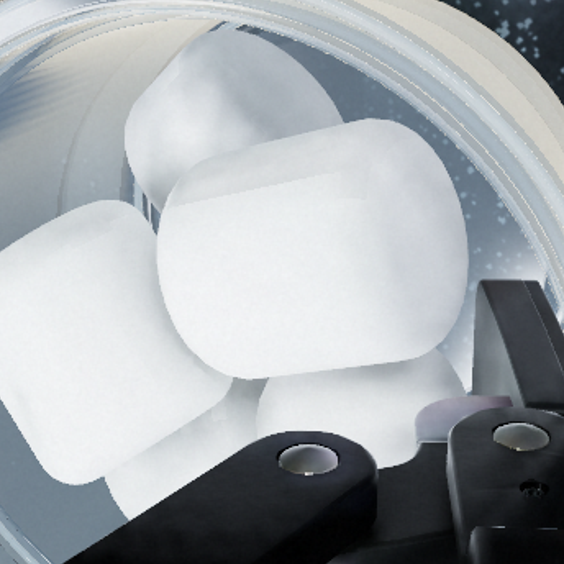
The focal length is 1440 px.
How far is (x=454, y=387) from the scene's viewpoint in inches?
6.84

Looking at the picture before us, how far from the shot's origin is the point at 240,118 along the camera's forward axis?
0.570 ft

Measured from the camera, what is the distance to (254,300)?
0.507 ft

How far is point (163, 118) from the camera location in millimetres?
179

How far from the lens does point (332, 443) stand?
12.2 cm

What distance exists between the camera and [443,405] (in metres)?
0.141

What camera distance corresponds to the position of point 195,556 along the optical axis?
0.106m

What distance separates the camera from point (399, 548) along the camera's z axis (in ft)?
0.388

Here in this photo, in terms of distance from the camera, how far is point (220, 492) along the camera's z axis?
0.115 meters
